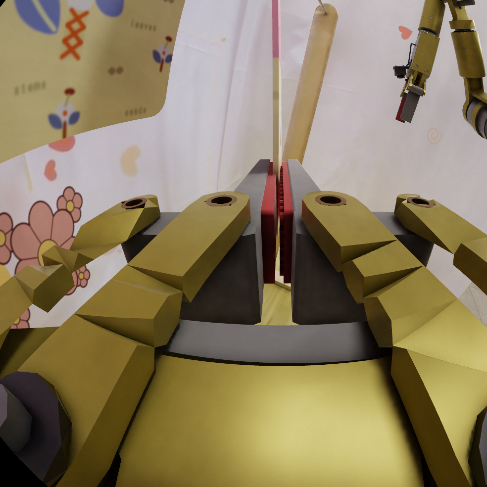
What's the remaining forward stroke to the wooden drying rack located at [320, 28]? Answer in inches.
7.9 inches
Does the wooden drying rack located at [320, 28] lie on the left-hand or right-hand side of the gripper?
Right
